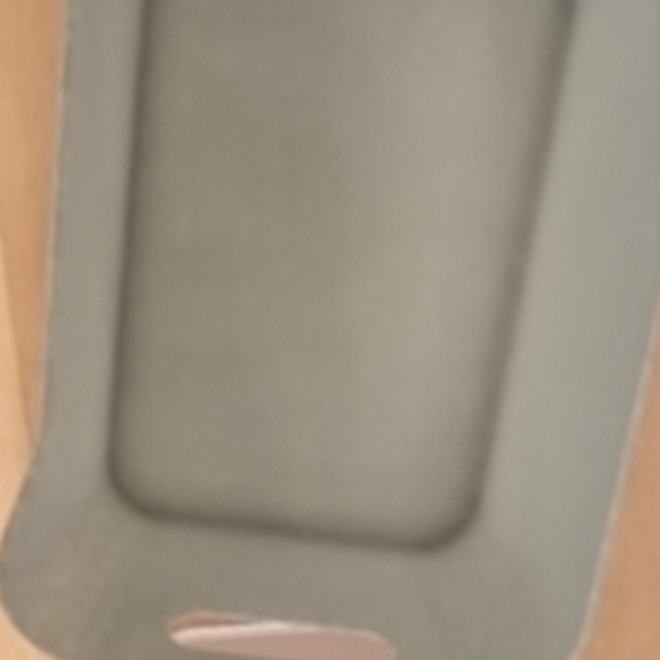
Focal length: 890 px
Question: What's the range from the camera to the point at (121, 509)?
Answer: 26.4 cm

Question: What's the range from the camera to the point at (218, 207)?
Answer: 26.2 cm

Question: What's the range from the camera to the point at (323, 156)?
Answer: 26.1 cm

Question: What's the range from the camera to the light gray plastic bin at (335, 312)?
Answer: 26.7 cm

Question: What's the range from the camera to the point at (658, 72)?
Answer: 20.4 cm

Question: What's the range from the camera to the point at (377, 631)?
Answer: 22.5 cm

